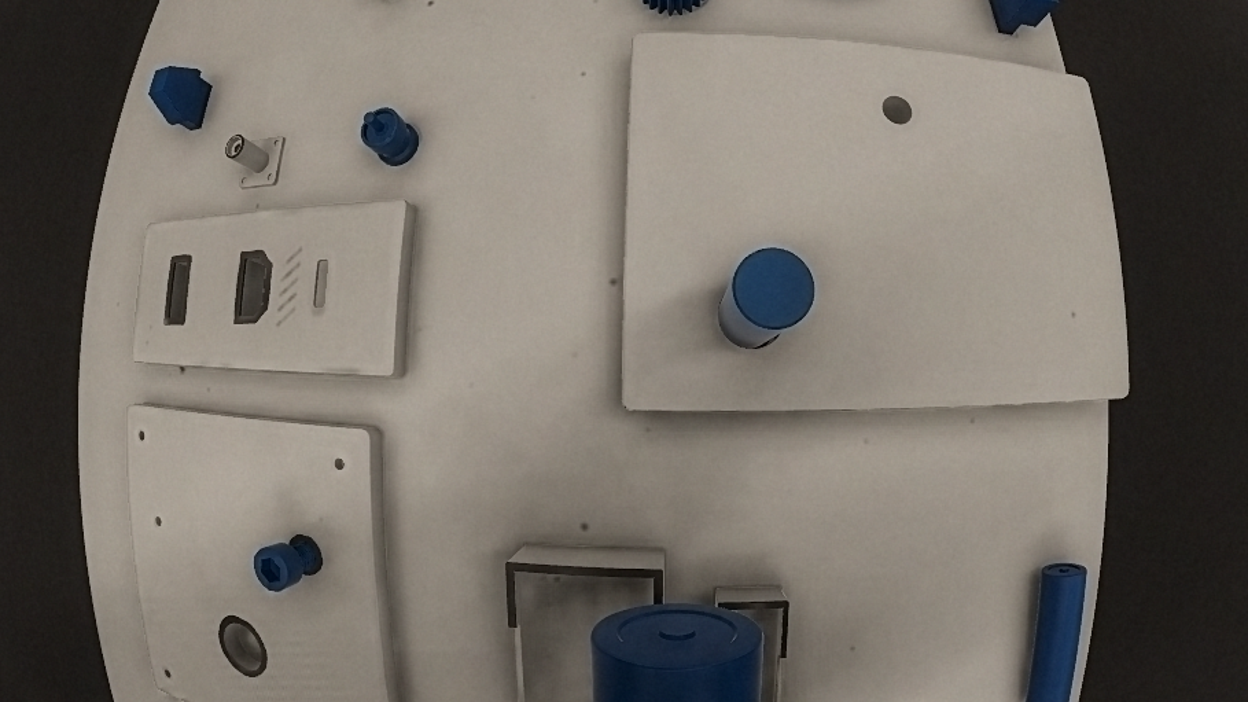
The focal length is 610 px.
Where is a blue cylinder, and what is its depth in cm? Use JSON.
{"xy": [766, 304], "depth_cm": 11.4}
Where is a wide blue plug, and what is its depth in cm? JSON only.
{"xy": [1027, 6], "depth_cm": 15.4}
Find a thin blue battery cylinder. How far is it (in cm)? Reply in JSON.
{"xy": [1061, 599], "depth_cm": 14.0}
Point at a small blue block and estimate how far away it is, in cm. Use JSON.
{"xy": [179, 89], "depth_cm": 15.6}
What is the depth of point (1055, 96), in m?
0.158
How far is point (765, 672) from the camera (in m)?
0.149
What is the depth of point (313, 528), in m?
0.148
